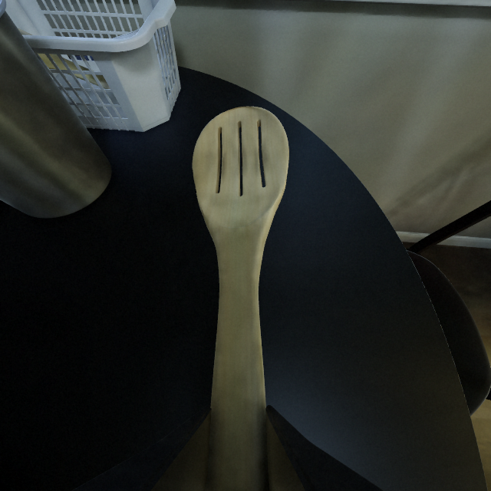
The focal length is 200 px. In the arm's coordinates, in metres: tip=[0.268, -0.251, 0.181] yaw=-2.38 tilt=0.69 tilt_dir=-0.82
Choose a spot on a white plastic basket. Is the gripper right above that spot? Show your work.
White plastic basket: pixel (136, 71)
Spot straight below the gripper: (240, 372)
Gap right in the image ≈ -0.136 m
Gap up in the image ≈ 0.343 m
Image right, in the arm's axes = (cos(yaw), sin(yaw)) = (cos(-2.38), sin(-2.38)) = (-0.724, -0.690)
Image up, in the arm's axes = (-sin(yaw), cos(yaw)) = (0.690, -0.724)
Move = gap right · image right + gap up · image up = -0.136 · (-0.724, -0.690) + 0.343 · (0.690, -0.724) = (0.335, -0.154) m
New position = tip + move = (0.268, -0.251) + (0.335, -0.154) = (0.603, -0.405) m
Distance to move = √(0.335² + (-0.154)²) = 0.369 m
Lined up (within 0.02 m)? 0.369 ≥ 0.02, so no
